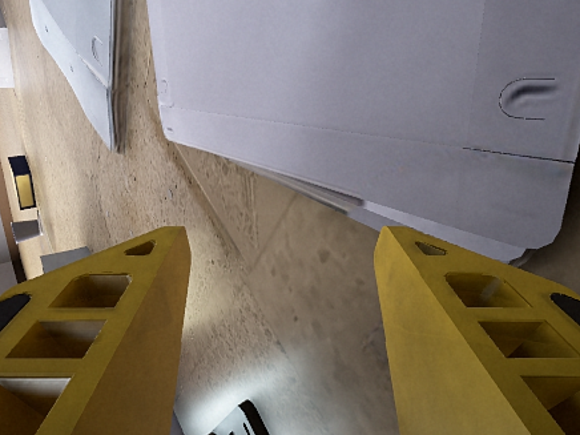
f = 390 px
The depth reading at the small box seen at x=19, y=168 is one hundred twenty-two centimetres.
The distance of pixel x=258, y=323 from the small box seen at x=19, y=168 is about one hundred thirty-one centimetres.
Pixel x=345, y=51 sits thirteen centimetres from the camera.
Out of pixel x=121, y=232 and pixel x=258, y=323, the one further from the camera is pixel x=121, y=232.
